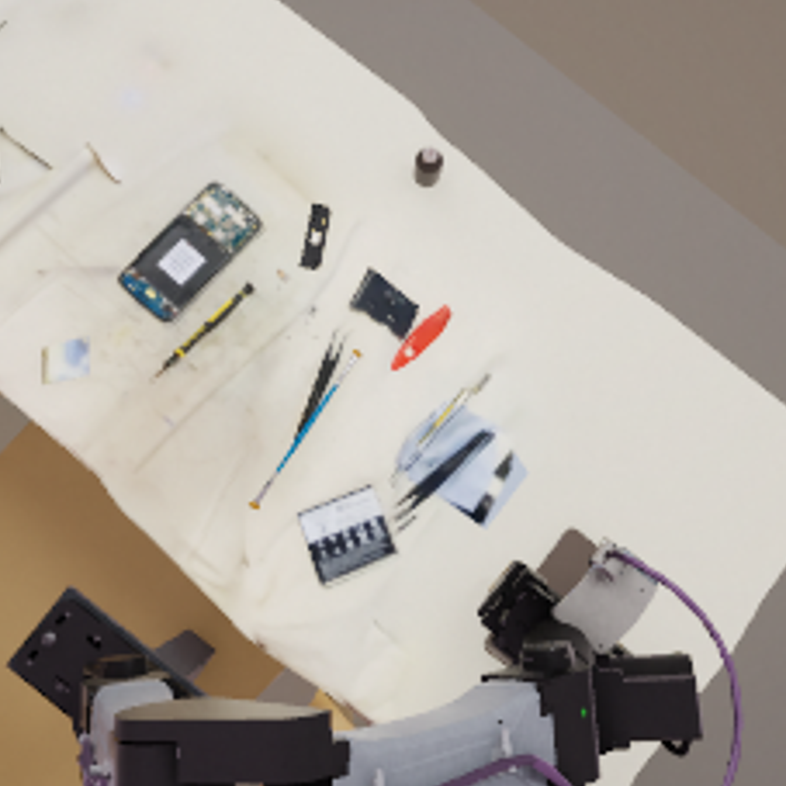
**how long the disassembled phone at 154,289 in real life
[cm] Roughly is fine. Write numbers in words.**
fourteen centimetres

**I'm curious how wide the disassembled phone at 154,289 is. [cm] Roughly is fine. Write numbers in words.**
seven centimetres

